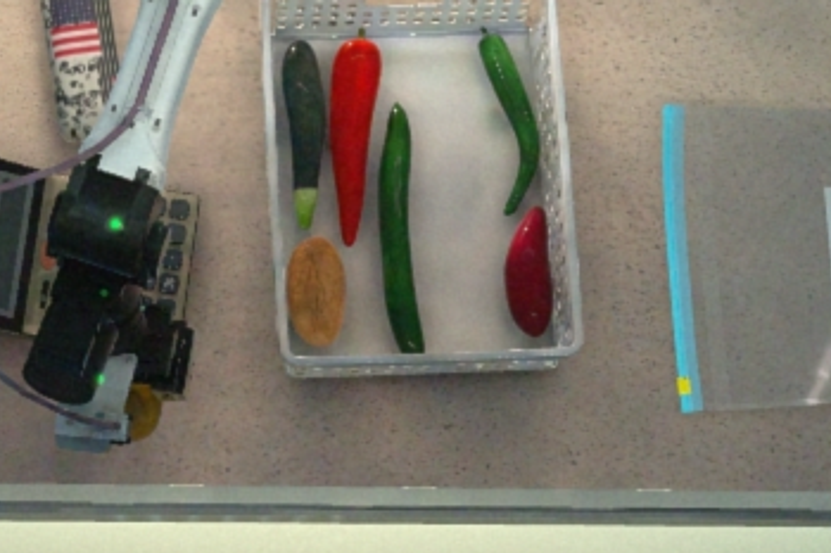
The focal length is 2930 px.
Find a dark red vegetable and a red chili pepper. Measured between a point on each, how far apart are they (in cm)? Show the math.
Dark red vegetable: at (528, 276), depth ≈ 245.9 cm
Red chili pepper: at (352, 60), depth ≈ 250.5 cm
Gap in the image plane ≈ 23.7 cm
Depth gap = 250.5 - 245.9 = 4.6 cm
Total distance = √(gap in the image plane² + depth gap²) = √(23.7² + 4.6²) = 24.1 cm
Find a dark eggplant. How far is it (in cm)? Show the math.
Pixel: (307, 115)
Edges: (298, 40), (315, 208)
Span in the image = √((315 - 298)² + (208 - 40)²) = 169 px
Actual span ≈ 14.7 cm
Depth = focal length · actual span / span in the image = 2930 · 14.7 / 169 = 254.9 cm
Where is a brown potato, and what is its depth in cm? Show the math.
Pixel: (324, 319)
Edges: (316, 237), (316, 345)
Span in the image = 345 - 237 = 108 px
Actual span ≈ 9.2 cm
Depth = focal length · actual span / span in the image = 2930 · 9.2 / 108 = 249.6 cm
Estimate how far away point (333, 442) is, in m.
2.456
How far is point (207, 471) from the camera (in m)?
2.445
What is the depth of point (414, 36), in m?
2.551
